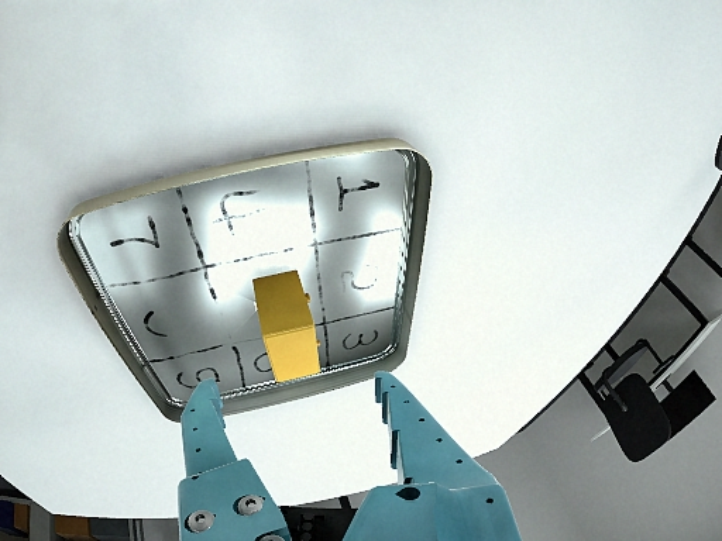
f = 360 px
From the camera, how far is point (408, 34), in centimeters? Leave out the unit.
12.7
Does the yellow block at (288, 337) appear deeper in the image than point (499, 396)? Yes or no?
No
Tell me how far into the scene point (295, 292) sits, measured from the camera. In centimeters, please. Leave out the unit.
17.4
What's the camera depth reading for point (244, 430), in centimeters? Leave out the unit.
28.7
Is point (303, 62) in excess of 30 cm from the lens? Yes or no?
No
